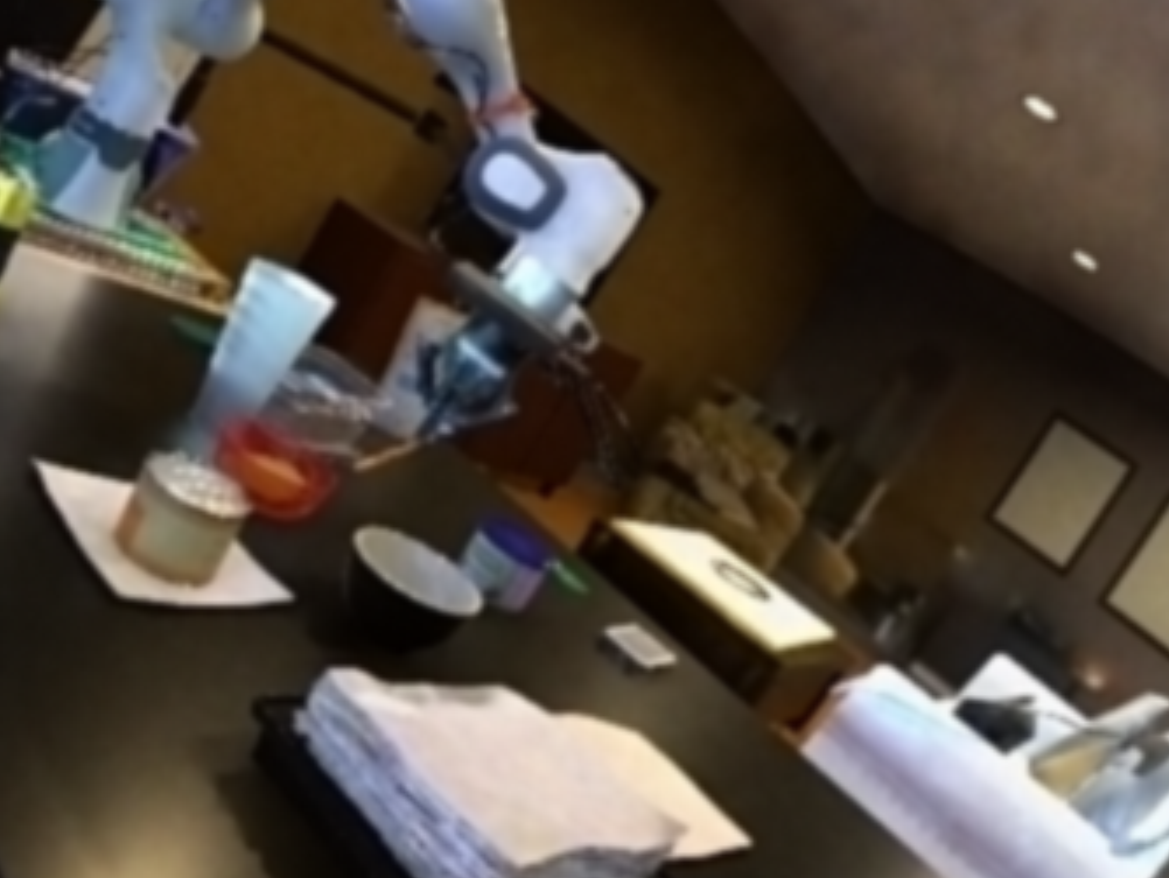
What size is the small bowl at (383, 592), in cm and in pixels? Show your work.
Real size ≈ 9.9 cm
Edges: (346, 569), (461, 626)
Size in pixels = √((461 − 346)² + (626 − 569)²) = 128 px
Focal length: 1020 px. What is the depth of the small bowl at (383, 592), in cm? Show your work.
Depth = focal length × real size / size in pixels = 1020 × 9.9 / 128 = 78.9 cm
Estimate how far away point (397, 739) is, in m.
0.523
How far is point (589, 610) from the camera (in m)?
1.185
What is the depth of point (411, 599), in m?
0.752
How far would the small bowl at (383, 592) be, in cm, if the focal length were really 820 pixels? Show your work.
Depth = focal length × real size / size in pixels = 820 × 9.9 / 128 = 63.4 cm
